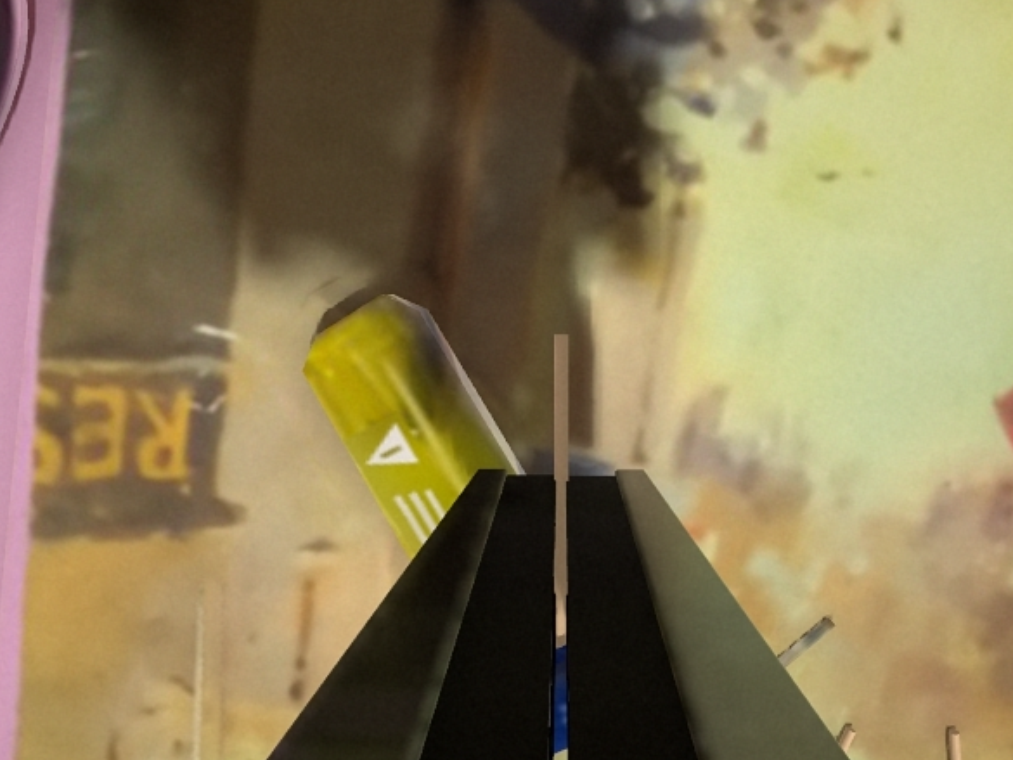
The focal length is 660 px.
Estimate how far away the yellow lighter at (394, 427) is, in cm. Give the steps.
Real span: about 2.7 cm
Edge pixels: (349, 454), (471, 382)
Span in pixels = sqrt((471 - 349)^2 + (454 - 382)^2) = 142 px
Depth = focal length * real span / span in pixels = 660 * 2.7 / 142 = 12.5 cm
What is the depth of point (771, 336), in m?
0.13
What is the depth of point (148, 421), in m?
0.13
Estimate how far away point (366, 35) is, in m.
0.12
